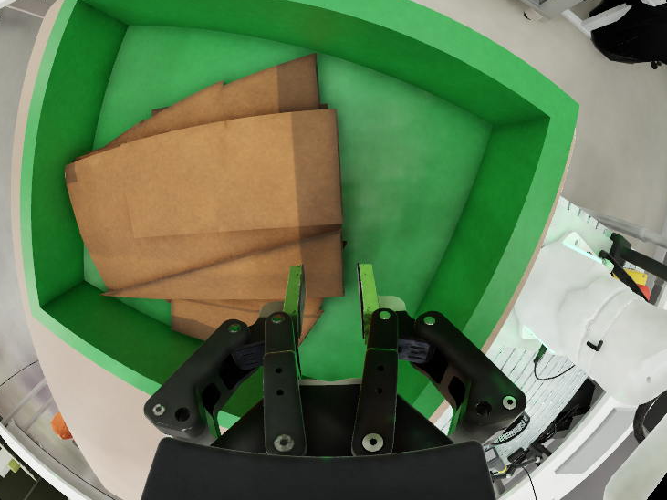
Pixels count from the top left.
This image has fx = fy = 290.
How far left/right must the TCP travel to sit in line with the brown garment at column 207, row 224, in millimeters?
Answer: Left by 82mm.
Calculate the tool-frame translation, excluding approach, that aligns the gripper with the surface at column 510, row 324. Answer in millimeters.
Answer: Right by 285mm and down by 199mm.
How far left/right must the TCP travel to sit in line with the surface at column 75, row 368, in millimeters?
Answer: Left by 376mm.
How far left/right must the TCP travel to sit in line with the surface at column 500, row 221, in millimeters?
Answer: Right by 100mm.
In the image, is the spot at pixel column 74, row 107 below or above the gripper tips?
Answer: Above.
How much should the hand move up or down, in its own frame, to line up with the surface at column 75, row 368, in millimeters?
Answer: Down by 208mm.
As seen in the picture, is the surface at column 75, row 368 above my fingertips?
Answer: No.
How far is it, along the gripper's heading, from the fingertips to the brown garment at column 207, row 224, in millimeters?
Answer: ~28mm.
